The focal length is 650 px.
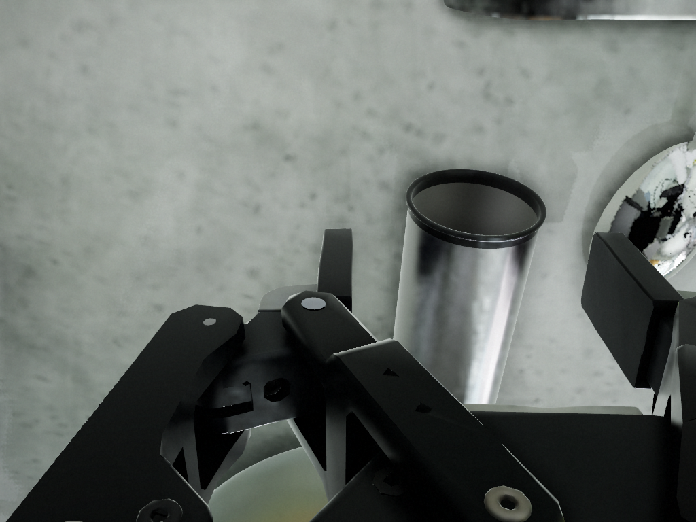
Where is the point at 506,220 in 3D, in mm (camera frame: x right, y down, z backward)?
(42, -11, -172)

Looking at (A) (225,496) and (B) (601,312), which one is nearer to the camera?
(B) (601,312)

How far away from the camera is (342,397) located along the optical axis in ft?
0.318

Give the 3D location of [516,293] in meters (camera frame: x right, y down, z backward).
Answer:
(0.041, 0.008, -0.158)

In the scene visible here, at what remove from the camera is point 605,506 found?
8.1cm

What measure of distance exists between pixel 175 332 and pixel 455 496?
0.058 metres

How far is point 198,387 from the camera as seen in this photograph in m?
0.101

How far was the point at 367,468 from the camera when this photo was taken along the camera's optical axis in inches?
3.41

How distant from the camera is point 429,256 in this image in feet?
0.498

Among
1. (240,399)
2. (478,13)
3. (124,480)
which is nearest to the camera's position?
(124,480)

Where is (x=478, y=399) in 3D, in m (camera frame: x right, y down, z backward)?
(0.035, 0.037, -0.175)

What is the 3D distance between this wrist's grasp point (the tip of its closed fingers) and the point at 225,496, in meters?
0.117

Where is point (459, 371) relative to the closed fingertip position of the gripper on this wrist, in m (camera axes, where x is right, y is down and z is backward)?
(-0.002, 0.029, 0.004)

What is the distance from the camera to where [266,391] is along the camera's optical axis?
0.119 m

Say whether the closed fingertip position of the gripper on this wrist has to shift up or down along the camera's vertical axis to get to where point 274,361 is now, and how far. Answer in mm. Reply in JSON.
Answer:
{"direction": "down", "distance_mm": 19}

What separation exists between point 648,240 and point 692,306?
47mm

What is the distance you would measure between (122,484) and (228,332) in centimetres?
3.6

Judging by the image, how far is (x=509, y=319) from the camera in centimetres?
16.2

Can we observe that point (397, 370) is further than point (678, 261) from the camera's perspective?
No

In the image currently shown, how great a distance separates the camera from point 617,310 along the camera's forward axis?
146mm

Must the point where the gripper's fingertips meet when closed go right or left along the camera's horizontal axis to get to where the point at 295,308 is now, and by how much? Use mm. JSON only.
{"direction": "left", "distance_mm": 40}

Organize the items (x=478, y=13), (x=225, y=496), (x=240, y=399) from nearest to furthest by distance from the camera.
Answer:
(x=240, y=399)
(x=478, y=13)
(x=225, y=496)

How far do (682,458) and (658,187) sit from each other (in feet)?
0.322

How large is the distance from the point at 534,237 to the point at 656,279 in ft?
0.090

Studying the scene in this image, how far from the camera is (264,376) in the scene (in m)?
0.116
